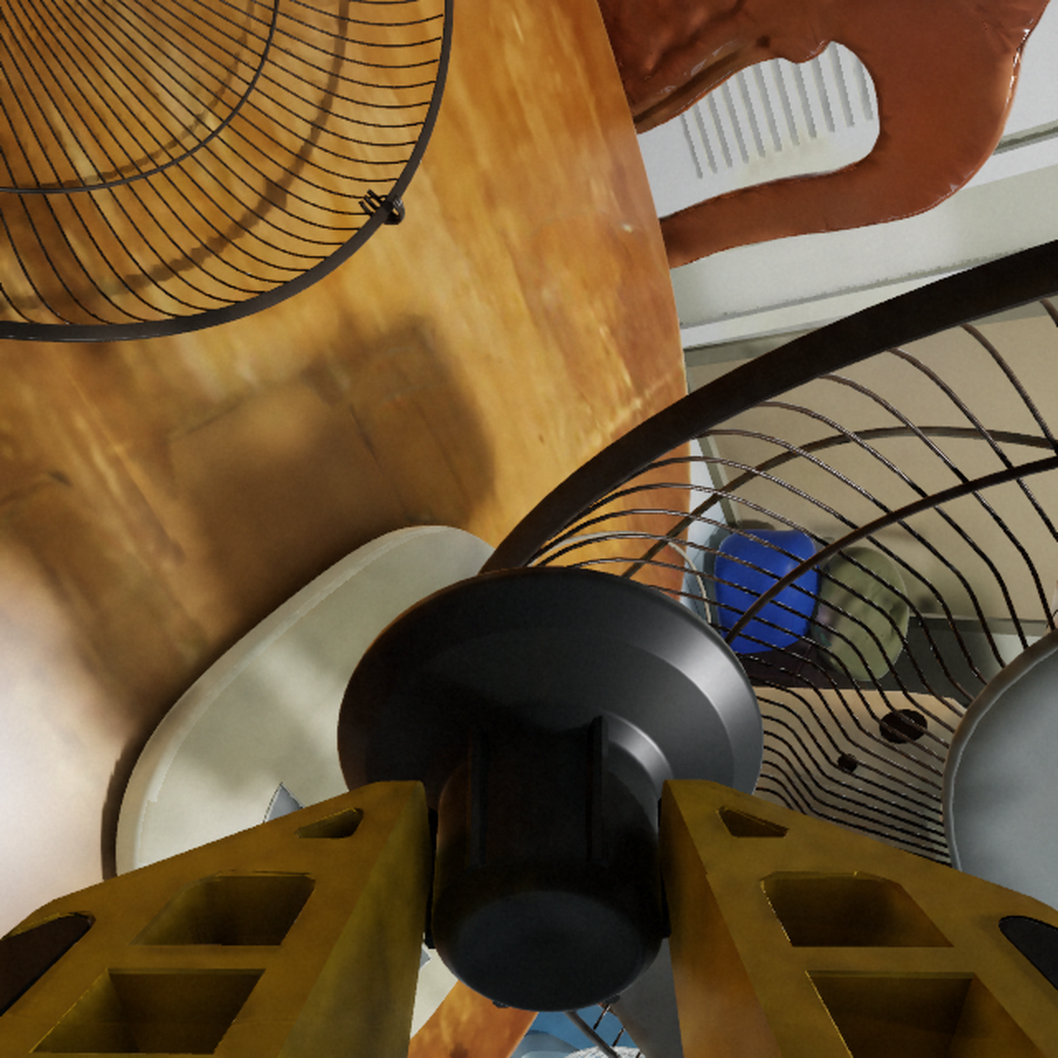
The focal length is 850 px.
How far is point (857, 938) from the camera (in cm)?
7.2
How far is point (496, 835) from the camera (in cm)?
8.8
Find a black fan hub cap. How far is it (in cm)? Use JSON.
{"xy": [491, 675], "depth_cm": 10.1}
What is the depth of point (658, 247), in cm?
69.4
